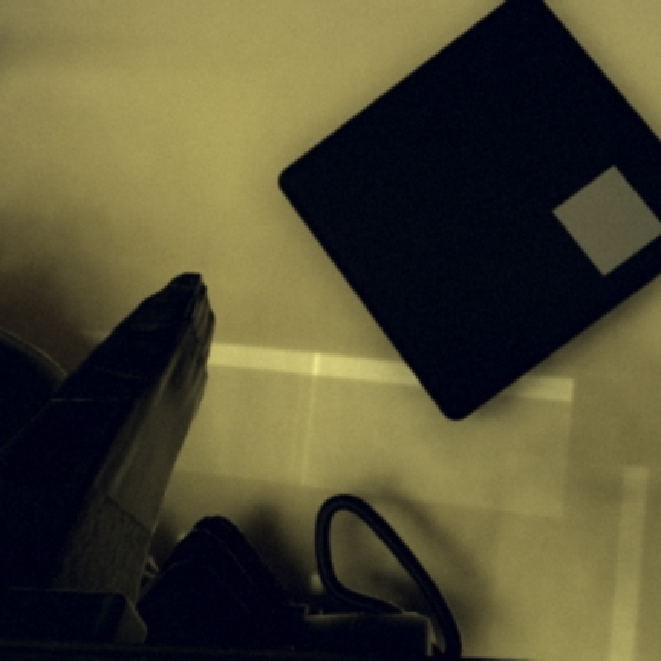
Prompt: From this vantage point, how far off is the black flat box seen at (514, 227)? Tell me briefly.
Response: Approximately 18.7 cm.

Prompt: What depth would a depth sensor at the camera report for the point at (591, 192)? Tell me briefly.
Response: Close to 18.5 cm.

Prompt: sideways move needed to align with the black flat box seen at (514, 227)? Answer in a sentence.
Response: I'd say 1.5 cm right.

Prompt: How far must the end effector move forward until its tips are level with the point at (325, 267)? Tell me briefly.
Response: About 6.9 cm along the axis.

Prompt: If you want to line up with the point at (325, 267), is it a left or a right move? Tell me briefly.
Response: Going by the photo, left.

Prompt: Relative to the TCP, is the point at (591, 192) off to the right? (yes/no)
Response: Yes

